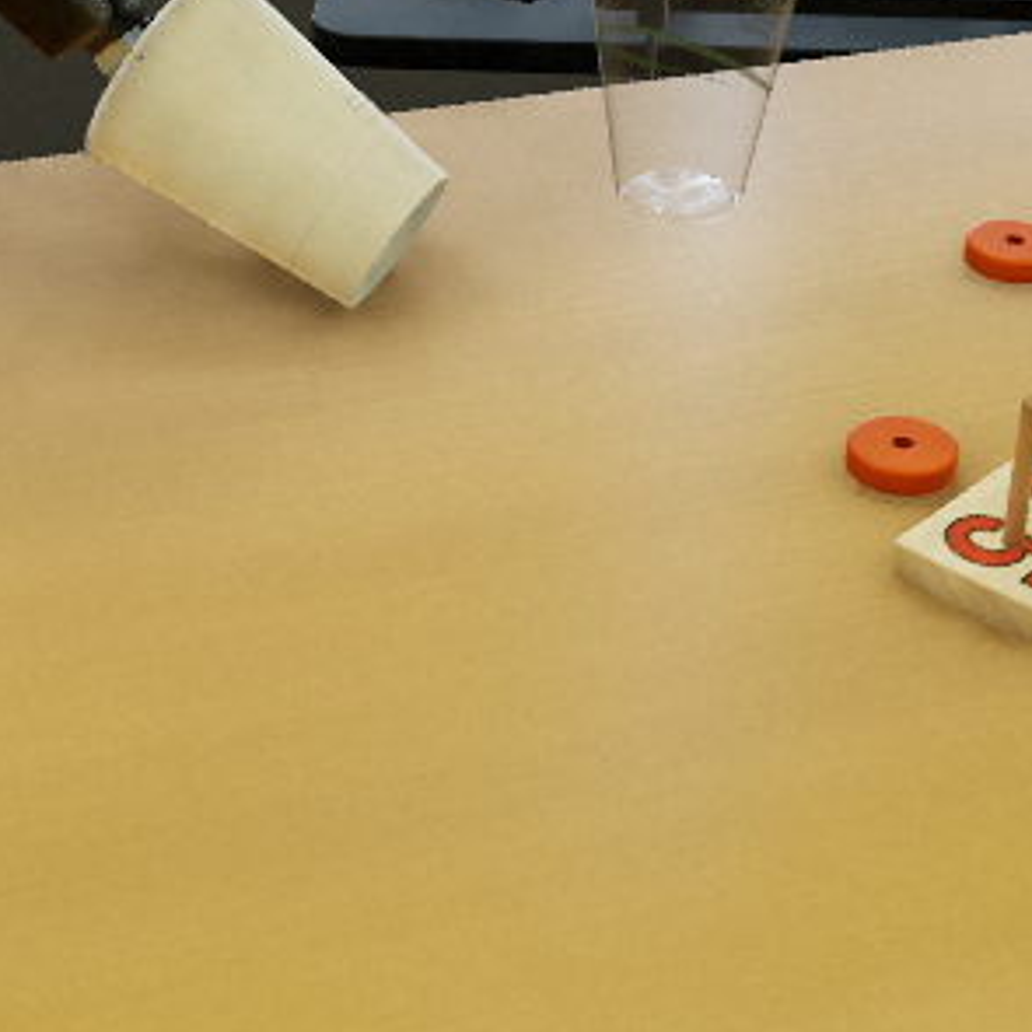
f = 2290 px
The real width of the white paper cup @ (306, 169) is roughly 72mm.
